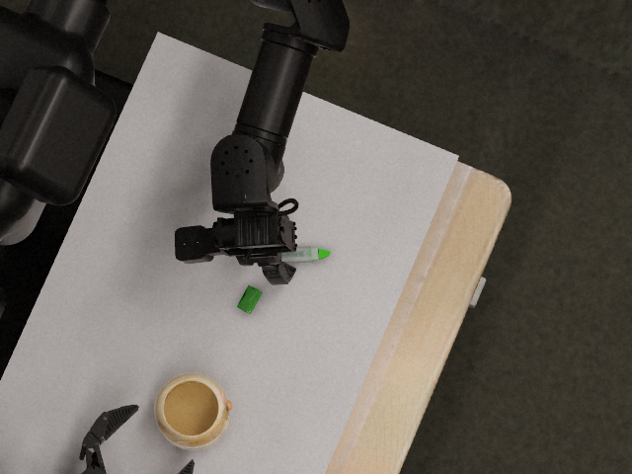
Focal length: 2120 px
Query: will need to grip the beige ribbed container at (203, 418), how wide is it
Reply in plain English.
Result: Somewhere near 12 centimeters.
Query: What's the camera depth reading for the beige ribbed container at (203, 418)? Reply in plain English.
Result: The beige ribbed container at (203, 418) sits about 313 centimeters away.
